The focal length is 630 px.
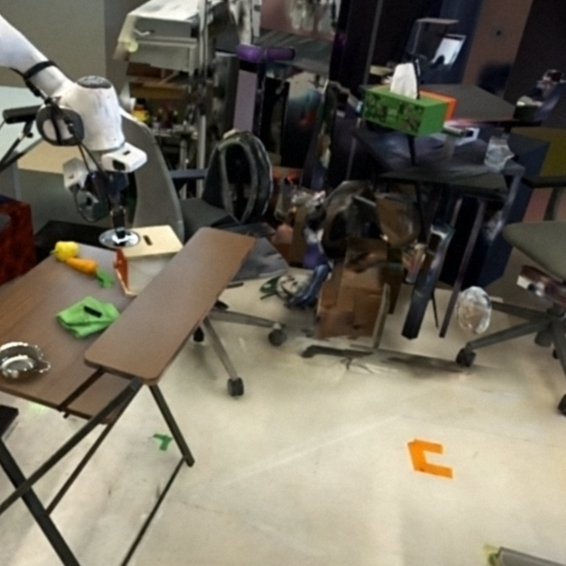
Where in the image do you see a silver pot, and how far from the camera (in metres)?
(25, 354), 1.268 metres

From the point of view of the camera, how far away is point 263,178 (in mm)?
2175

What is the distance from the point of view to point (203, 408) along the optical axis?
226.6 cm

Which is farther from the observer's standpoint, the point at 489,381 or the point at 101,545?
the point at 489,381

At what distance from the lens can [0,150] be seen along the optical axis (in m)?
2.269

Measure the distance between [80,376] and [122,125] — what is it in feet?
3.318

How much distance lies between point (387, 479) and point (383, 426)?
0.252m

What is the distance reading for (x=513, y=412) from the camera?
2.488 metres

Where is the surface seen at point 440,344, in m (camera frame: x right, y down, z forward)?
(0.641, 0.267, 2.828)

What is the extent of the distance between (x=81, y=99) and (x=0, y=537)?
1.232 meters

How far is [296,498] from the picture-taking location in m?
1.966

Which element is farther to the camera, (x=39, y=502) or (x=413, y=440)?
(x=413, y=440)

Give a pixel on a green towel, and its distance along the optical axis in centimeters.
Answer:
(101, 317), 139.2 centimeters

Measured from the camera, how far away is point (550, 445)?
2.355 metres

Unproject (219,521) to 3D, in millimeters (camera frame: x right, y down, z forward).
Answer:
(-189, 709, 1839)

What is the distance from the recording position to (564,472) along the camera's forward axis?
2.247 m

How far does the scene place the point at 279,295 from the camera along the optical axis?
297.3 cm

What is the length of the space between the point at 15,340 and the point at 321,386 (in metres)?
1.392
